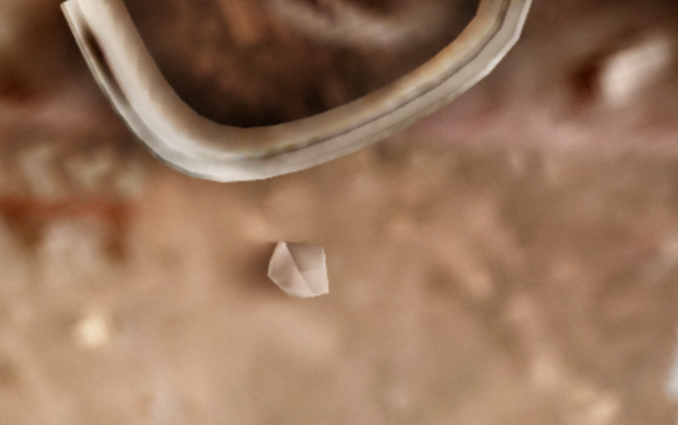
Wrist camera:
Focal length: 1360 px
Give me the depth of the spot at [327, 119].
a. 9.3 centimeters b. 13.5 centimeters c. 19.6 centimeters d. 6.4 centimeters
b. 13.5 centimeters

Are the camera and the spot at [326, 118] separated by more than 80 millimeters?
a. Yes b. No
a. Yes

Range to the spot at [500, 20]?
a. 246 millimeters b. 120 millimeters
b. 120 millimeters

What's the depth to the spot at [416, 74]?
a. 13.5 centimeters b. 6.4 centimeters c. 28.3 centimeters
a. 13.5 centimeters

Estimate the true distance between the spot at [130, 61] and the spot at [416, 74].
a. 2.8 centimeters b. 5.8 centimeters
a. 2.8 centimeters

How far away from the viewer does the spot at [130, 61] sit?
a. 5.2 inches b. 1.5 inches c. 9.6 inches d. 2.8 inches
a. 5.2 inches

